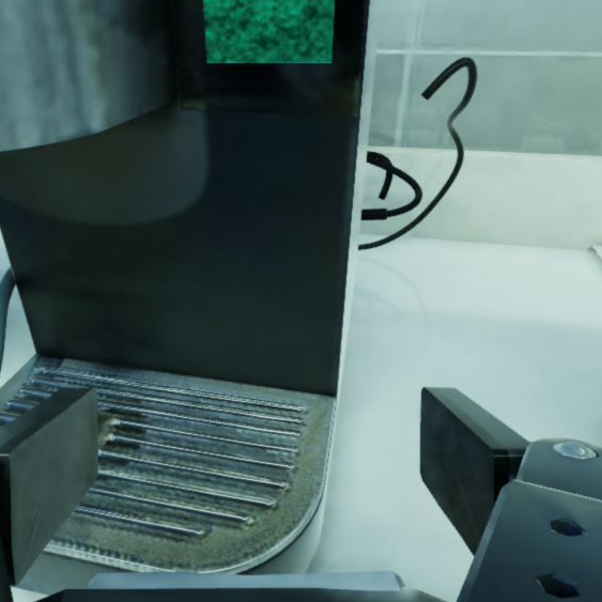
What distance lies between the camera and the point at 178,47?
0.206 meters

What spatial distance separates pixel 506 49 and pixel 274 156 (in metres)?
0.403

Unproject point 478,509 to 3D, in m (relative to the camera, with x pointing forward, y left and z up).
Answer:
(0.084, -0.029, -0.034)

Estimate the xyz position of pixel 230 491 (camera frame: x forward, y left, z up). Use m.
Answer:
(0.231, 0.033, -0.089)

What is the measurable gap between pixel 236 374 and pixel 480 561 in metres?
0.264

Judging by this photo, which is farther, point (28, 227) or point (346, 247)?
point (28, 227)

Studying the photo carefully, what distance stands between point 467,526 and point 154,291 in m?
0.222

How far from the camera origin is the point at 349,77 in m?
0.202

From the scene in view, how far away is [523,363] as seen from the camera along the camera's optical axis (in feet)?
1.285

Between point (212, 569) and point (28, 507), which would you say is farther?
point (212, 569)

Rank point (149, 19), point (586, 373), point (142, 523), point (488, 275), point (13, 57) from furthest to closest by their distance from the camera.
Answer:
point (488, 275) → point (586, 373) → point (142, 523) → point (149, 19) → point (13, 57)

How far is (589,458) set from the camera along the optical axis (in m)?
0.068

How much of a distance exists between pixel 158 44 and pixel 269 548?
214 mm

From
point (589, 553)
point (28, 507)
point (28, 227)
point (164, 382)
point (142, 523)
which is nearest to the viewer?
point (589, 553)

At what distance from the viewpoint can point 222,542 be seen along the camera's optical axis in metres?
0.210

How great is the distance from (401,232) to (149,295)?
0.339m

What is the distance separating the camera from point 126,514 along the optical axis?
217 mm

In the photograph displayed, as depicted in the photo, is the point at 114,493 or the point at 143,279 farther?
the point at 143,279

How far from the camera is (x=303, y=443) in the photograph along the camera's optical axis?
0.854 ft

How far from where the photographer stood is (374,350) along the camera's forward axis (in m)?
0.399

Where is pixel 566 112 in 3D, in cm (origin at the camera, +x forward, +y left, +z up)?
(52.5, -28.0, 20.0)

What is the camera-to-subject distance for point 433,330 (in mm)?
425

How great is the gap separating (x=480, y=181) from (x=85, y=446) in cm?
53.9
